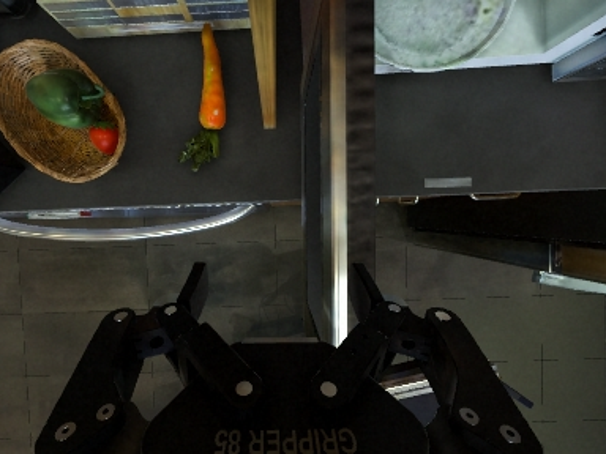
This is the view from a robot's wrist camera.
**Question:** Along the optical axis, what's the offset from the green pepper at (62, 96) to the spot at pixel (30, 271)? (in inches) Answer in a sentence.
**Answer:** Along the optical axis, the spot at pixel (30, 271) lies beyond the green pepper at (62, 96) by 33.9 inches.

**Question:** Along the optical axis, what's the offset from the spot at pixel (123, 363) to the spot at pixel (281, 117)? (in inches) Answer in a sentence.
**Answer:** Along the optical axis, the spot at pixel (281, 117) lies beyond the spot at pixel (123, 363) by 14.7 inches.

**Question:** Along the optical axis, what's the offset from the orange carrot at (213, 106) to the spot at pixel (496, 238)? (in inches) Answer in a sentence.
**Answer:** Along the optical axis, the spot at pixel (496, 238) lies beyond the orange carrot at (213, 106) by 17.2 inches.

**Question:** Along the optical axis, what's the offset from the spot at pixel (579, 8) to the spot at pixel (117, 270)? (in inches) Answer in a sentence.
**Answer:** Along the optical axis, the spot at pixel (117, 270) lies beyond the spot at pixel (579, 8) by 33.5 inches.

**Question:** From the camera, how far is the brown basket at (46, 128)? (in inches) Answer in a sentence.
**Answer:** From the viewpoint of this photo, the brown basket at (46, 128) is 17.0 inches away.

